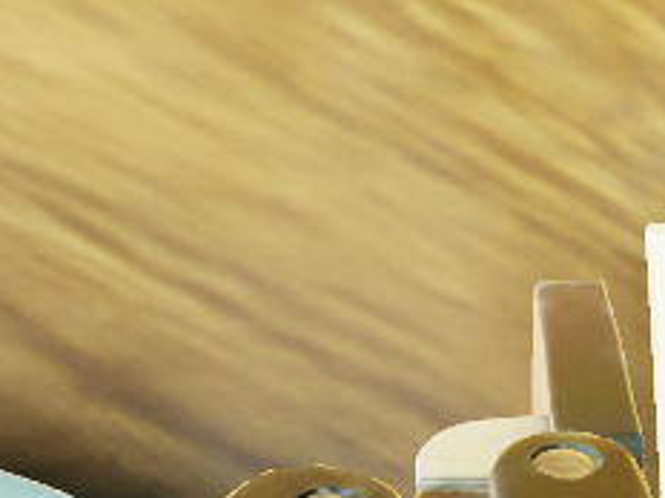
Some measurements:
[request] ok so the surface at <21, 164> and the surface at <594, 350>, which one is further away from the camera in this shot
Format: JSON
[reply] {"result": "surface at <21, 164>"}
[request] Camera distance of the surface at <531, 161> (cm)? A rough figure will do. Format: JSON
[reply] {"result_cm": 17}
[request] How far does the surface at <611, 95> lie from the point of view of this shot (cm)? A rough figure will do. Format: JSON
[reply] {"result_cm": 17}
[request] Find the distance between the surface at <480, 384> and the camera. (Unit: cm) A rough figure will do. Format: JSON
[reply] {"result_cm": 19}
